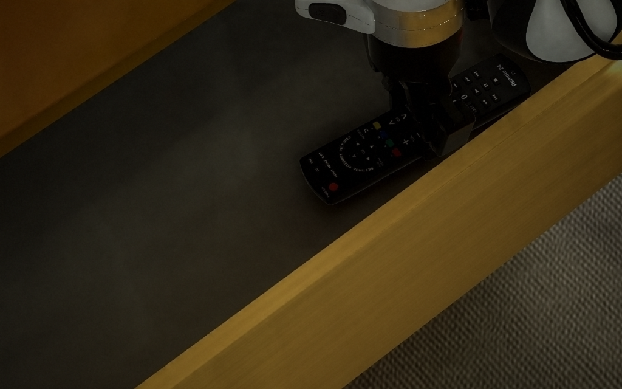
Pixel [466, 123] — depth (metres)? No need to be exact. Format: JSON
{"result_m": 1.2}

If I'm looking through this camera, how far away is the black remote seen at [393, 148] (metres)? No need to be exact. Format: JSON
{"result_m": 1.3}

Pixel [107, 155] nearer to the lens than pixel [59, 20]? Format: JSON
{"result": false}

What's the distance to pixel [195, 185] from the camera position (metres)? No need to be exact. Format: JSON
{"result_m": 1.3}

Give an estimate of the distance between pixel [195, 185] and the black remote seen at [393, 148]. Answer in metres. No need to be exact. Format: JSON
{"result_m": 0.2}

Is pixel [59, 101] farther from the camera than pixel [560, 275], or is it the other way around? Format: JSON
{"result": "pixel [560, 275]"}

